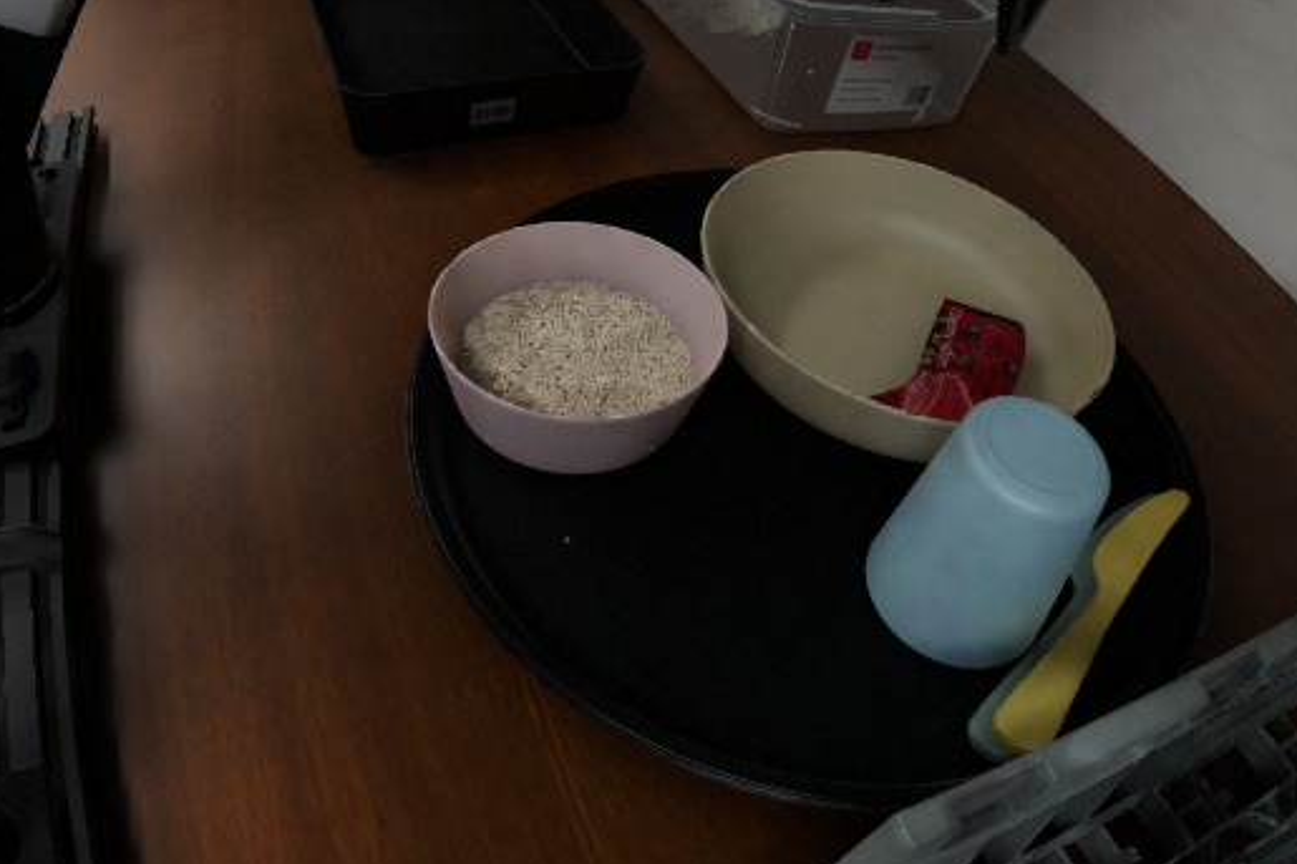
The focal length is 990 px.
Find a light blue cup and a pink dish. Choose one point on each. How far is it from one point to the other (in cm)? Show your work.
Light blue cup: pixel (1023, 469), depth ~ 32.4 cm
Pink dish: pixel (605, 245), depth ~ 41.8 cm
Offset across the image ~ 18.9 cm
Depth offset = 41.8 - 32.4 = 9.4 cm
Distance = sqrt(offset across the image**2 + depth offset**2) = sqrt(18.9**2 + 9.4**2) = 21.1 cm
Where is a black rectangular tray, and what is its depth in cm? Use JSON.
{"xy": [484, 54], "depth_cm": 58.8}
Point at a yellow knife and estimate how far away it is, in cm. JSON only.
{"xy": [1043, 693], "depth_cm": 35.7}
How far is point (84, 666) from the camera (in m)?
0.284
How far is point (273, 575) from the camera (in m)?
0.331
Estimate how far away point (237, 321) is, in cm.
40.1
